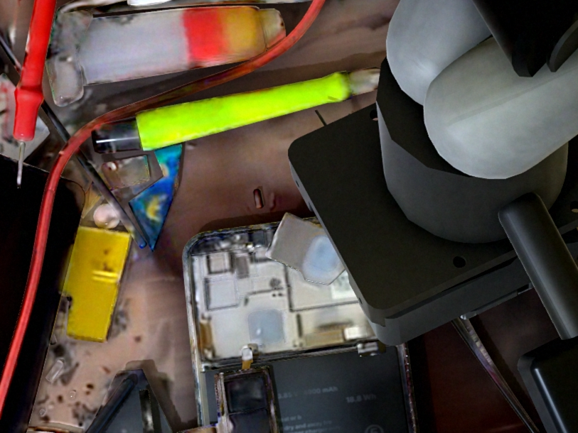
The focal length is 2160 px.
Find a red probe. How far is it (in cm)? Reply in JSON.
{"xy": [38, 47], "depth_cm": 81.1}
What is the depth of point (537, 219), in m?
0.632
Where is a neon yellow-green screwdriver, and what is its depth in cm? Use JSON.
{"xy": [168, 128], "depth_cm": 82.7}
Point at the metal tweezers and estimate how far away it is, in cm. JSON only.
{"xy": [468, 330], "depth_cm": 79.4}
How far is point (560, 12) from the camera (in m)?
0.557
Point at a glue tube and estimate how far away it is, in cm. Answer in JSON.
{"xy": [72, 35], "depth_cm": 83.4}
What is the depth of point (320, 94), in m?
0.834
